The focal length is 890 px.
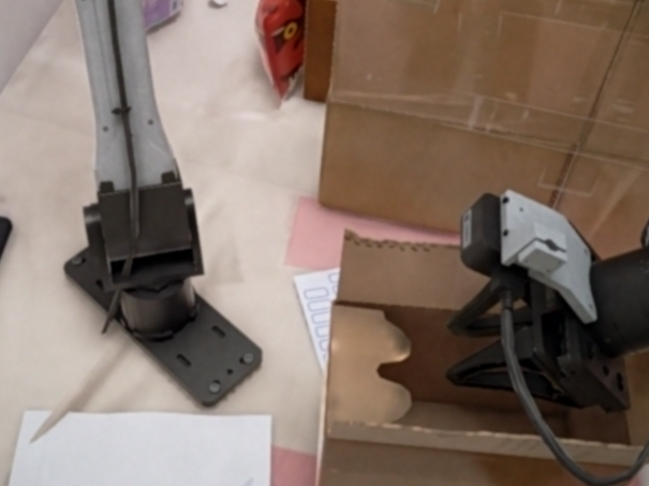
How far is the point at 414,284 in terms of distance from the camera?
2.076ft

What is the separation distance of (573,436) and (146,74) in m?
0.436

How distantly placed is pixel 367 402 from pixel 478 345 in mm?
122

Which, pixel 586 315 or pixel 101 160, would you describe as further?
pixel 101 160

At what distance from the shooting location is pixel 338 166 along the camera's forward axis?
0.830 meters

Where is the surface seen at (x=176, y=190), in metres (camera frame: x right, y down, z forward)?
(-0.114, -0.040, 0.679)

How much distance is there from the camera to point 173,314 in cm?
74.5

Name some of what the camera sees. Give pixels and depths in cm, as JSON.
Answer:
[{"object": "white paper sheet", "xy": [86, 457], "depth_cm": 70.5}]

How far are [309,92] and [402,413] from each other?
0.461 meters

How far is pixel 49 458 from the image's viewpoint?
0.702 m

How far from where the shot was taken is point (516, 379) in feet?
1.504

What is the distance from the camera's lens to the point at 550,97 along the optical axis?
715 millimetres

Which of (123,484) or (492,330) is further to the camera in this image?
(123,484)

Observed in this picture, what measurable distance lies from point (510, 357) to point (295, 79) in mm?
564

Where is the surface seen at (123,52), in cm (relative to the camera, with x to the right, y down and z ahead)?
(-14.5, -13.8, 63.2)

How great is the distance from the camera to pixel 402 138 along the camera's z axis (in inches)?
30.90

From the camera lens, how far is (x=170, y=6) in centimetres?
102.1

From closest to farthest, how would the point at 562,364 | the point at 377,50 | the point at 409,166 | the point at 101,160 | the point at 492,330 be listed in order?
the point at 562,364 < the point at 492,330 < the point at 101,160 < the point at 377,50 < the point at 409,166
